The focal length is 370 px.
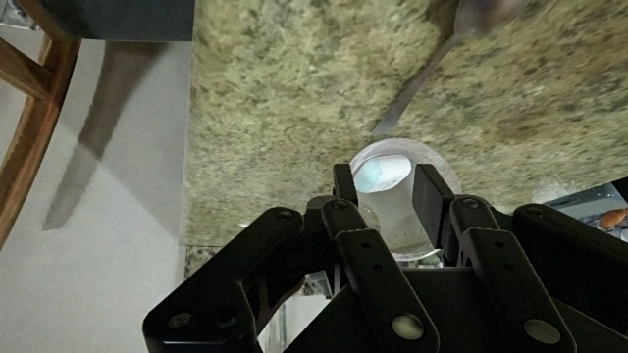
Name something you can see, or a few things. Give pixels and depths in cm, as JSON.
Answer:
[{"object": "small rounded container", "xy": [387, 175], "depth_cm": 31.8}, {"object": "metal spoon", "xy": [470, 20], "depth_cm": 17.0}]

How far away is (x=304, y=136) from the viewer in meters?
0.31

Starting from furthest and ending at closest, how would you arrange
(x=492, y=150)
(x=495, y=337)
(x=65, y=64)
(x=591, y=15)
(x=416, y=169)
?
(x=65, y=64) > (x=492, y=150) > (x=591, y=15) > (x=416, y=169) > (x=495, y=337)

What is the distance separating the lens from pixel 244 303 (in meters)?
0.08

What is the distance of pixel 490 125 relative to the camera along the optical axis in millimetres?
298

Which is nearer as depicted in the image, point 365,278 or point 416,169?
point 365,278

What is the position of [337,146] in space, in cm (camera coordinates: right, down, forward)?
(2.1, -2.7, 32.7)

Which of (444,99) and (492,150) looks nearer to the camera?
(444,99)

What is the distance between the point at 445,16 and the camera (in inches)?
7.30

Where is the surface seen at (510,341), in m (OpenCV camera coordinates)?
(0.037, 0.031, 0.069)

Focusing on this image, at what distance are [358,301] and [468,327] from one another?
0.93 inches

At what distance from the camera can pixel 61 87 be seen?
0.68m

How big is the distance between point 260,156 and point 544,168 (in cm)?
30.4

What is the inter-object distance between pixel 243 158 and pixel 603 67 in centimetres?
27.8

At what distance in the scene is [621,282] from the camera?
0.09 metres

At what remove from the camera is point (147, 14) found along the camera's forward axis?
598 millimetres

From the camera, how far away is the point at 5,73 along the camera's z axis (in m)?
0.59
